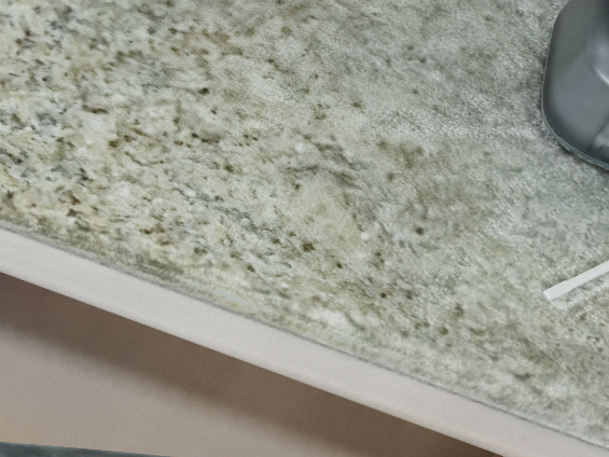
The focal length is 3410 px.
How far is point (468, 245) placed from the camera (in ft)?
8.153

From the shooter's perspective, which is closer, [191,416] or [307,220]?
[307,220]

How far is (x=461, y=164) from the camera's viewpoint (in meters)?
2.533

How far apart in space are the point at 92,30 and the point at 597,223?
1.336ft

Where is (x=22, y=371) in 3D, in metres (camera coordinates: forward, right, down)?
(3.215, -0.265, 0.134)

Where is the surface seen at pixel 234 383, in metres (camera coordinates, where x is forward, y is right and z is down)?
(3.192, -0.065, 0.145)

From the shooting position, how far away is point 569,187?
2.565 meters

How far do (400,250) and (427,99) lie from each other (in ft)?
0.514

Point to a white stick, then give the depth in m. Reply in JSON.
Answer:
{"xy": [589, 276], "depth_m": 2.507}

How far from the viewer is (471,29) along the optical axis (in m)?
2.628

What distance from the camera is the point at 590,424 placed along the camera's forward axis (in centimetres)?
243.9

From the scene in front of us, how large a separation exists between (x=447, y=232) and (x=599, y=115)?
6.35 inches

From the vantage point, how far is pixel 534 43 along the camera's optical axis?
8.684ft

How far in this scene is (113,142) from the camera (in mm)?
2406

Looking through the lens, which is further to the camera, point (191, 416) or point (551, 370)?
point (191, 416)

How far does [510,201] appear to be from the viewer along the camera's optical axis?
253.1cm

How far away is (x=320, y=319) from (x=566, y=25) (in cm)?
36.8
